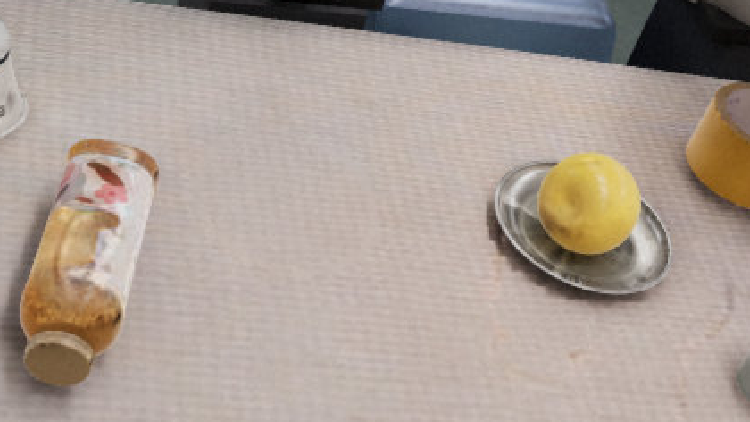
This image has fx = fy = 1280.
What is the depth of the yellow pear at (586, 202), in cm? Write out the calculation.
Physical span ≈ 7.2 cm
Endpoints: (537, 202), (641, 202)
Apparent span = 641 - 537 = 104 px
Distance = focal length × physical span / apparent span = 1280 × 7.2 / 104 = 88.6 cm
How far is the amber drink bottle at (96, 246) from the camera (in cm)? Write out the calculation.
Physical span ≈ 5.8 cm
Endpoints: (42, 233), (137, 257)
Apparent span = √((137 - 42)² + (257 - 233)²) = 98 px
Distance = focal length × physical span / apparent span = 1280 × 5.8 / 98 = 75.8 cm
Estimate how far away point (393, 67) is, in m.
1.070
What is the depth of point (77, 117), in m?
0.931
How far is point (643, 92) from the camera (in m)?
1.129
